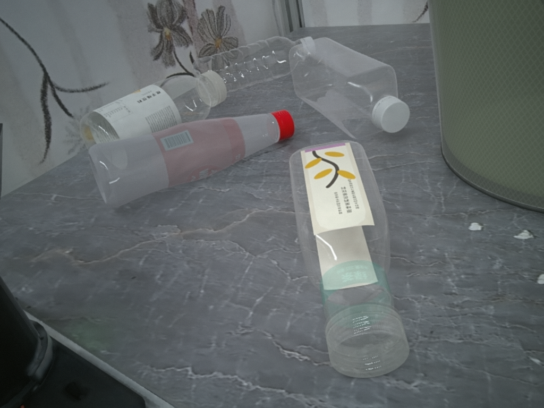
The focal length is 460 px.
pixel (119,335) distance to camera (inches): 11.7
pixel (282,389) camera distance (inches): 9.5
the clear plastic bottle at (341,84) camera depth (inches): 16.9
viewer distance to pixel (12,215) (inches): 18.4
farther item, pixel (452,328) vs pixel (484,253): pixel (484,253)
